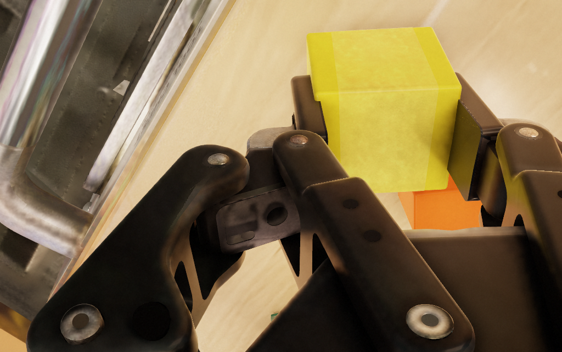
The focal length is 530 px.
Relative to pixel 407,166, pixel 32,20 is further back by 2.1 inches.
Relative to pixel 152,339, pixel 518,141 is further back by 1.8 inches.
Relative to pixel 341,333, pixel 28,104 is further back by 5.8 inches.
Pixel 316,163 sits 4.3 inches from the camera.
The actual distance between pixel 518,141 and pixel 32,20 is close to 7.1 inches.
